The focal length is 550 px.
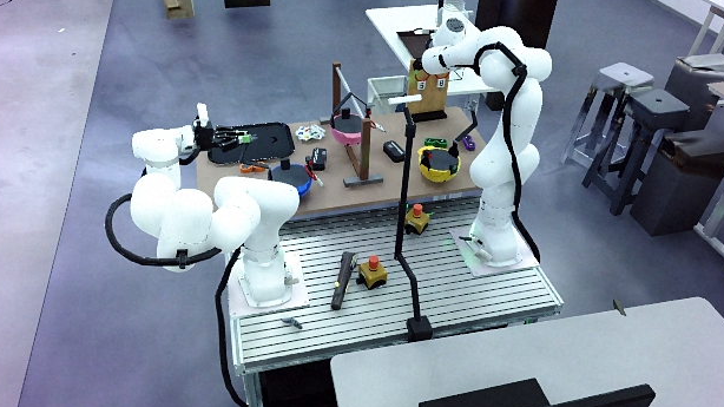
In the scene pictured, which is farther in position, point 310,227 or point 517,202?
point 310,227

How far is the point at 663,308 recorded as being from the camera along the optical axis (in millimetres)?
1852

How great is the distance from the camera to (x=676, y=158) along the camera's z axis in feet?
9.776

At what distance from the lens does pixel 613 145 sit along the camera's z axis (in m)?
3.471

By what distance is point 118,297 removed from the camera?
2771 millimetres

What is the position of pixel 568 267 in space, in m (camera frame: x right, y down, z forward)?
(1.135, 0.349, 3.037)

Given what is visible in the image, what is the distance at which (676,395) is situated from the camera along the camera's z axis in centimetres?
160.0

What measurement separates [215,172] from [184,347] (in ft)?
3.036

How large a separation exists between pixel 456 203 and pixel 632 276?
138.2 cm

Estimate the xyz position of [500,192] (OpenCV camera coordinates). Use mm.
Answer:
(470, -36, 1878)

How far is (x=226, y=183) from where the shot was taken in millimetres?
1632

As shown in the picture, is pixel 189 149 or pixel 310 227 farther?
pixel 310 227

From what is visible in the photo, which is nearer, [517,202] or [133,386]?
[517,202]

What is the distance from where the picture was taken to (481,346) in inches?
67.37

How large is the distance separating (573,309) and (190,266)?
2.094 m

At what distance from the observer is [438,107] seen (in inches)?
99.15

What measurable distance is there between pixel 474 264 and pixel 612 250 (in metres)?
1.575
